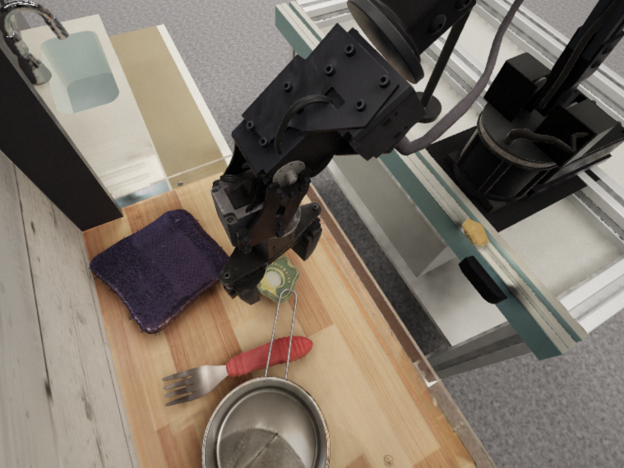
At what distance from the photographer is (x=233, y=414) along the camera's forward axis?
318 mm

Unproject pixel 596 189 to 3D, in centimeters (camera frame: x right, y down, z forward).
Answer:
(35.4, -5.7, 46.5)

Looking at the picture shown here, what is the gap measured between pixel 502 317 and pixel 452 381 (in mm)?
210

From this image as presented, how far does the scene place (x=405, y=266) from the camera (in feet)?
2.473

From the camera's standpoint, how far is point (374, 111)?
147 millimetres

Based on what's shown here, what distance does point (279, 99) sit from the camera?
17.0 centimetres

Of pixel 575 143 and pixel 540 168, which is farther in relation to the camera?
pixel 540 168

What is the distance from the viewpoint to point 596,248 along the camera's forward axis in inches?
18.54

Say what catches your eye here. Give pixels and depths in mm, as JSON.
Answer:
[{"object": "dark purple cloth", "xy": [143, 278], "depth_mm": 354}, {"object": "flat beige panel", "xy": [216, 132], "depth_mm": 556}, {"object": "metal pan", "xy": [247, 458], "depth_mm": 305}]

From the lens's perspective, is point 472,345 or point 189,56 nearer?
point 472,345

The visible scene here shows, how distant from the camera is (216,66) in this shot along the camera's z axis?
1248 mm

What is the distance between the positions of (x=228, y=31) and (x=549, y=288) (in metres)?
1.372

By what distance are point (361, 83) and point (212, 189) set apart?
107mm

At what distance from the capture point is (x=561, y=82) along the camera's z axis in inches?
12.18

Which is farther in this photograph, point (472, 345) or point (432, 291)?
point (432, 291)

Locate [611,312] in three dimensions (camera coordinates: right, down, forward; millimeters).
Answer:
(306, 79, 391)

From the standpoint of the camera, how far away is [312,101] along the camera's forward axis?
0.502 ft

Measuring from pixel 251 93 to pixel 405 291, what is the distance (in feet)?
2.649
